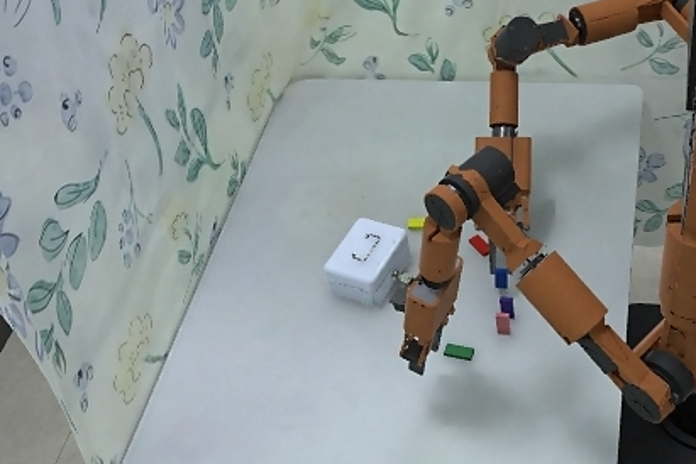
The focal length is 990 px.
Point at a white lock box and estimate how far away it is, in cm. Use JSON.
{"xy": [376, 271], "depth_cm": 149.4}
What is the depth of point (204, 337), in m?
1.525
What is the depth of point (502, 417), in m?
1.381
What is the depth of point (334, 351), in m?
1.484
